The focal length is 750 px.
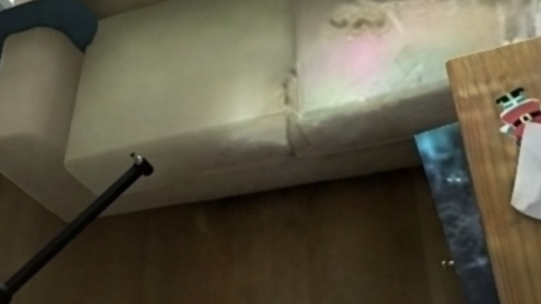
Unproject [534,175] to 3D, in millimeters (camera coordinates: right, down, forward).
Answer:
(379, 34, 1134)

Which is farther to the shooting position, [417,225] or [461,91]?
[417,225]

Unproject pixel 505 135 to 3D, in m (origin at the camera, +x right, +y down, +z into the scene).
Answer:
(0.353, -0.025, 1.184)

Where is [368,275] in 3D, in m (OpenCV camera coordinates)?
(0.272, 0.347, 2.153)

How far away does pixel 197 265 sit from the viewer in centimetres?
235.6

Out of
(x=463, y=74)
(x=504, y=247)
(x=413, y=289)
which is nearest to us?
(x=504, y=247)

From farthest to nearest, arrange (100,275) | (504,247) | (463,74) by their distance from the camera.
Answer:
(100,275) → (463,74) → (504,247)

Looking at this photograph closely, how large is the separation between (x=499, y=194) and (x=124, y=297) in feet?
5.04

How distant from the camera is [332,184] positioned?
2.34 m

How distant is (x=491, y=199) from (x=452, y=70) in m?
0.24

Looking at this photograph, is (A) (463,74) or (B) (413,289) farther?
(B) (413,289)

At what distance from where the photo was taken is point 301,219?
7.595ft

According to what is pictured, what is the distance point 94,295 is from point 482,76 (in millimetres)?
1605

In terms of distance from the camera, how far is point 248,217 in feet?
7.82

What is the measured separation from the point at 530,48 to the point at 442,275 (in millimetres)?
976

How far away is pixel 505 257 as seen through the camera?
3.577 ft

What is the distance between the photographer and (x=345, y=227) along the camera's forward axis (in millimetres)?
2253

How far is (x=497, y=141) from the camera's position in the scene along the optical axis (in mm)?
1183

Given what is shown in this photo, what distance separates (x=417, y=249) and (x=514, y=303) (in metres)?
1.09

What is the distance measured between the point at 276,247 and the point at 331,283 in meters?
0.21

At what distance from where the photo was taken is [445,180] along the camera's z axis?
177.7cm

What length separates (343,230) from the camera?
2249mm
